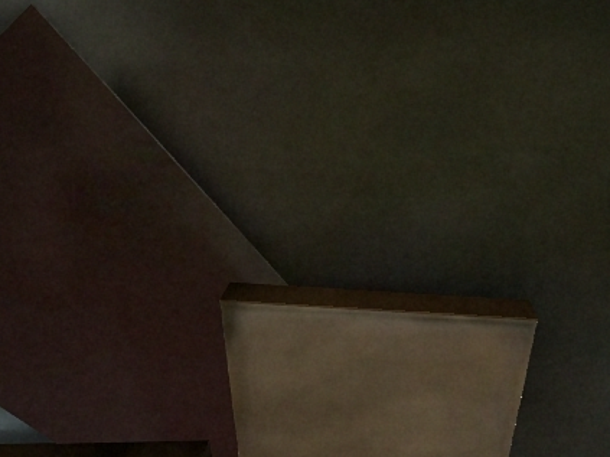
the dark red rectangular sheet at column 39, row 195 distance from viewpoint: 8 cm
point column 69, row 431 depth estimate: 11 cm
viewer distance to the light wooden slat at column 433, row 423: 8 cm
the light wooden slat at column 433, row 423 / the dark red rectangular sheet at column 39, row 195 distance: 8 cm
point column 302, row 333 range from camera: 8 cm
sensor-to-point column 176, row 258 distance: 8 cm
